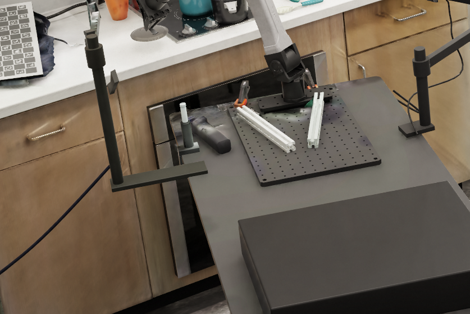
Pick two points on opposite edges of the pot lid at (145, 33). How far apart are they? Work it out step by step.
Real size ~ 11.1 cm
Opposite edges: (130, 35), (167, 32)
Size in the image = sqrt((167 - 130)**2 + (35 - 32)**2) = 37 px
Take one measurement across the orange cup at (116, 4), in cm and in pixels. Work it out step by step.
Real size ~ 7.0 cm
Opposite edges: (107, 8), (128, 1)
Size in the image = sqrt((128 - 107)**2 + (8 - 1)**2) = 22 px
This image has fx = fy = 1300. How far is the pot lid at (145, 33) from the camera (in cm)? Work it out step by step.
Distance from the camera = focal length * real size / size in the image = 1300 * 11.1 / 37 = 390.0 cm
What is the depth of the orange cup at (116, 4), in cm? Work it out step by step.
Distance from the camera = focal length * real size / size in the image = 1300 * 7.0 / 22 = 413.6 cm
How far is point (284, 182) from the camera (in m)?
3.154
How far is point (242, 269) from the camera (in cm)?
283.3
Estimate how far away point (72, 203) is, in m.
3.791
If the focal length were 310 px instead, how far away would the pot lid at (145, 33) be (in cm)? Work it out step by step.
Distance from the camera = focal length * real size / size in the image = 310 * 11.1 / 37 = 93.0 cm
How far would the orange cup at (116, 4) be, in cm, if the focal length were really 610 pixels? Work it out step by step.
Distance from the camera = focal length * real size / size in the image = 610 * 7.0 / 22 = 194.1 cm
